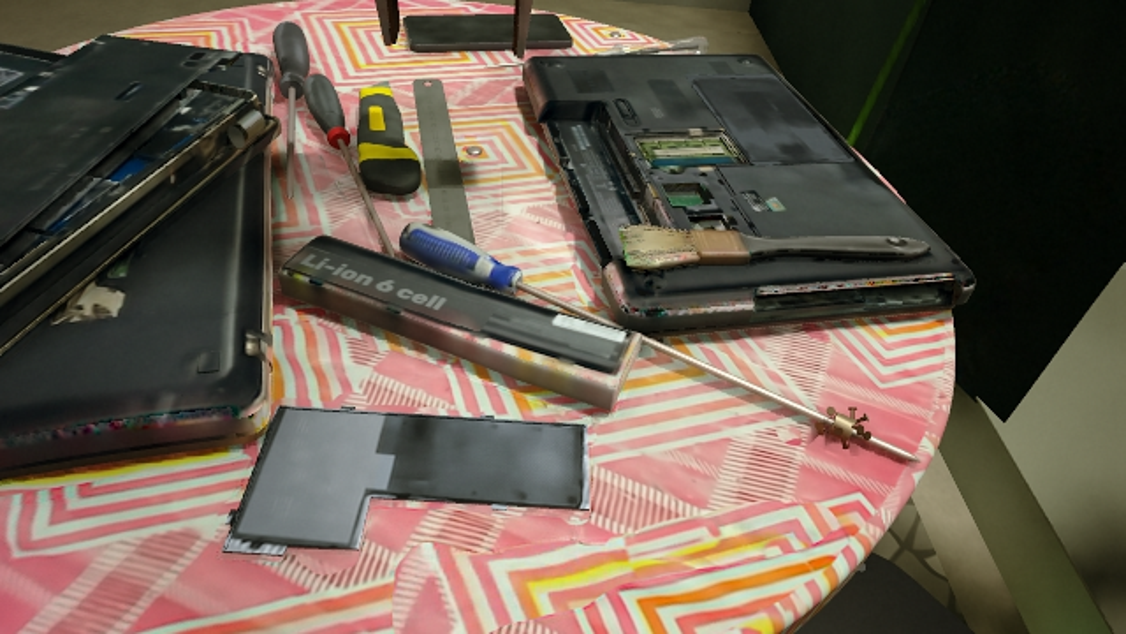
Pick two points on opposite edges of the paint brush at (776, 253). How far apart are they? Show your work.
True size ≈ 17.4 cm
Edges: (623, 246), (903, 260)
Size in the image = √((903 − 623)² + (260 − 246)²) = 280 px
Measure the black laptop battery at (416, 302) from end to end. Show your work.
True size ≈ 20.5 cm
Edges: (287, 259), (628, 373)
Size in the image = √((628 − 287)² + (373 − 259)²) = 360 px
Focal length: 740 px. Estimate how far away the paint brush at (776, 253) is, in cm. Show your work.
Depth = focal length × true size / size in the image = 740 × 17.4 / 280 = 46.0 cm
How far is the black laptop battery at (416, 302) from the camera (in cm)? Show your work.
Depth = focal length × true size / size in the image = 740 × 20.5 / 360 = 42.1 cm
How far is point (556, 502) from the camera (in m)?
0.343
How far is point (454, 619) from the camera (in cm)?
30.1
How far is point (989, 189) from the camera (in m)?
1.117
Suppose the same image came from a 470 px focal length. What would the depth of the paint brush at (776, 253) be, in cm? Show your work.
Depth = focal length × true size / size in the image = 470 × 17.4 / 280 = 29.2 cm
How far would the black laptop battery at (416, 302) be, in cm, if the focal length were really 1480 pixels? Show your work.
Depth = focal length × true size / size in the image = 1480 × 20.5 / 360 = 84.3 cm
